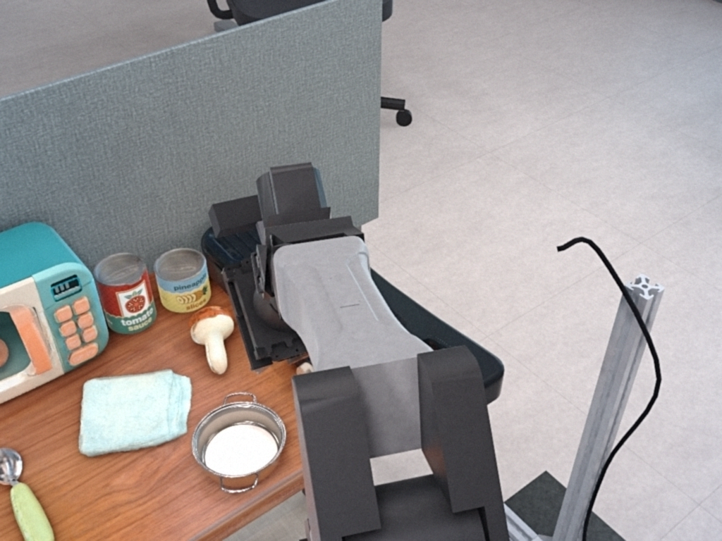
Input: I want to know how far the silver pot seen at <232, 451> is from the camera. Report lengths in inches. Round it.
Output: The silver pot seen at <232, 451> sits about 35 inches away.
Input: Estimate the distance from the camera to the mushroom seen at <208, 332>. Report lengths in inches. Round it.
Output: About 38 inches.
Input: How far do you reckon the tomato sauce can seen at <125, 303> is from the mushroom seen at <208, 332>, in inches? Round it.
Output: Just about 4 inches.
